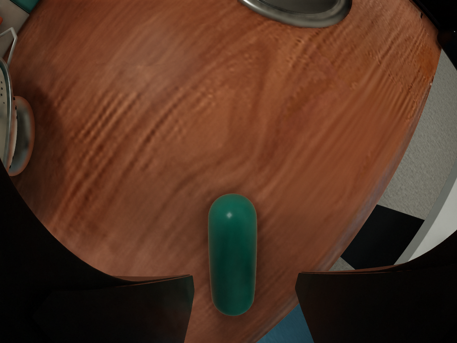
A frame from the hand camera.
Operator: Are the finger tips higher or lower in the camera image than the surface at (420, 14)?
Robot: In the camera image, the finger tips appear lower than the surface at (420, 14).
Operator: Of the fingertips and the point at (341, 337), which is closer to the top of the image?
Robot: The fingertips are nearer the top of the image than the point at (341, 337).
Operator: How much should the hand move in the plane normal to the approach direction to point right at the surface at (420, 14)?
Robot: It's 180 millimetres right and 191 millimetres up in the gripper's frame.
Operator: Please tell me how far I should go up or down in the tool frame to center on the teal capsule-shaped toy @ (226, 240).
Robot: You need 21 millimetres up.
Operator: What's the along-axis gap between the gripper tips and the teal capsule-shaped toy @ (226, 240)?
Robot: I'd say 8 millimetres.
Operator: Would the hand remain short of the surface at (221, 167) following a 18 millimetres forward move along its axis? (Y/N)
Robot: Y
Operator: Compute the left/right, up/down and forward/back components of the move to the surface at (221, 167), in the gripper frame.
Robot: Using the gripper's own axes, the move from the fingertips to the surface at (221, 167) is 12 millimetres left, 46 millimetres up and 40 millimetres forward.
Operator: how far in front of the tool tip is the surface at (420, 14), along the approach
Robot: 84 millimetres along the approach axis.
